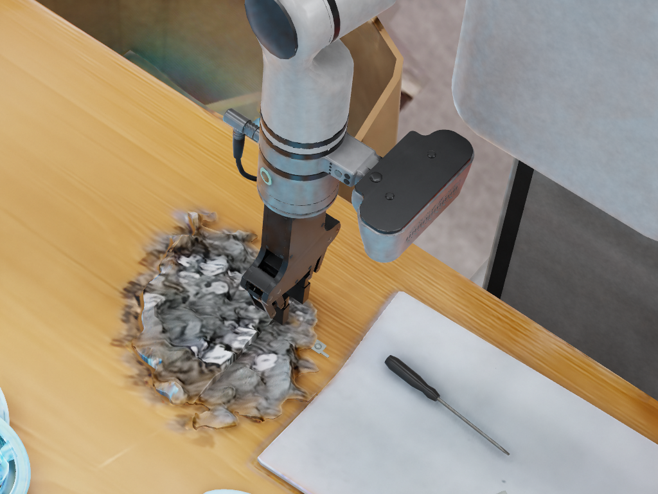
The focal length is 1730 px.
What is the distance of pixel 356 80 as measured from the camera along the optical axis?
6.684ft

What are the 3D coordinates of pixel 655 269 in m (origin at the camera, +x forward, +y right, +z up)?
(1.445, 0.272, -0.018)

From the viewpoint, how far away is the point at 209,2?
2.17 m

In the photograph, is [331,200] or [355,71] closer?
[331,200]

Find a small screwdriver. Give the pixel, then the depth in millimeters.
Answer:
(412,379), 1288 millimeters

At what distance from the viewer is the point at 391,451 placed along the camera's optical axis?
49.64 inches

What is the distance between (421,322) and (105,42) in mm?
1096

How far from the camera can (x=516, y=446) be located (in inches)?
50.00

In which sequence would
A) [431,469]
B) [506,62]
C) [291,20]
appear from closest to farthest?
[291,20] → [506,62] → [431,469]

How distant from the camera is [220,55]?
7.371 feet

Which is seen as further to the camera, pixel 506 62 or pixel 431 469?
pixel 431 469

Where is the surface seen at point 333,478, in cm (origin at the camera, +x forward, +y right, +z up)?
(124.4, 0.3, -16.6)

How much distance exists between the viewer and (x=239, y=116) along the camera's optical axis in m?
1.18

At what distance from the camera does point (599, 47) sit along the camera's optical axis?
1043mm

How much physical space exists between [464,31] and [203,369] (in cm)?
33.6

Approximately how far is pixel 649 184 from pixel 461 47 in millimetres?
155

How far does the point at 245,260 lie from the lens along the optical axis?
4.442 feet

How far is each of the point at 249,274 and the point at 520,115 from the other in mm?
233
